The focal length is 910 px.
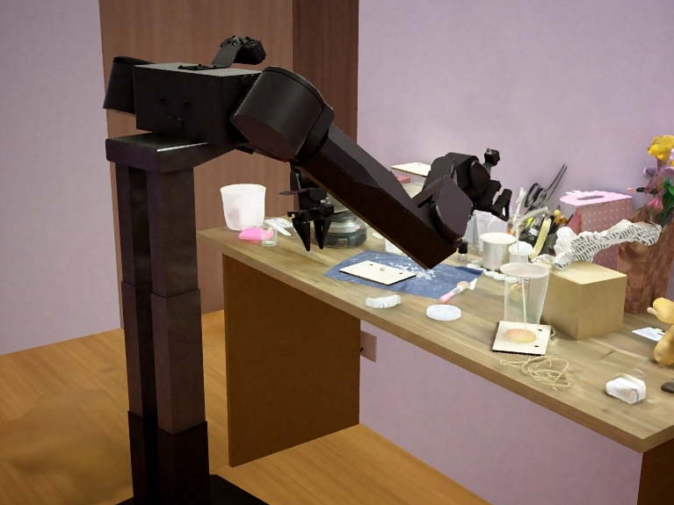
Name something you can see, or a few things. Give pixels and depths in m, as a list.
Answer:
- white mesh (583, 242): 1.786 m
- white plastic container (248, 202): 2.437 m
- small white case (634, 385): 1.494 m
- translucent cup (525, 310): 1.684 m

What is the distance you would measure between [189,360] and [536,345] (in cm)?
64.4

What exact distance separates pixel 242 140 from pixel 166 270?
26.1cm

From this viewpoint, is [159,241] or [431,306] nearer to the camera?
[159,241]

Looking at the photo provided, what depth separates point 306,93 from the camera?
1.467 metres

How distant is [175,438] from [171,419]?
3.9 cm

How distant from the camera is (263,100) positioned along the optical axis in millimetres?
1453

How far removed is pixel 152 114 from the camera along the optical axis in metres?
1.656

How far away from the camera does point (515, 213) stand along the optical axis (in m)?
2.216

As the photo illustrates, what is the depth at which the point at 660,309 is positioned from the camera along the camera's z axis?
5.388 ft

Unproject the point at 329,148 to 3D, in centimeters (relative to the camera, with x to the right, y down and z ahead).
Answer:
(-1.3, -17.2, 150.6)

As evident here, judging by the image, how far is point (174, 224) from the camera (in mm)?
1570

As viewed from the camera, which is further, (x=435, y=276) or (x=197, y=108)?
(x=435, y=276)

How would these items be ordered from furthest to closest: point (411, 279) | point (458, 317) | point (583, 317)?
1. point (411, 279)
2. point (458, 317)
3. point (583, 317)

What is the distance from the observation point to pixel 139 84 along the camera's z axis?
5.464 ft

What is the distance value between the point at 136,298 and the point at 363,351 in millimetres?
1320

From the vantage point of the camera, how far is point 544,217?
2095 mm

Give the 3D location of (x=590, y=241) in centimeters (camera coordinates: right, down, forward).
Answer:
(49.7, -2.1, 178.6)
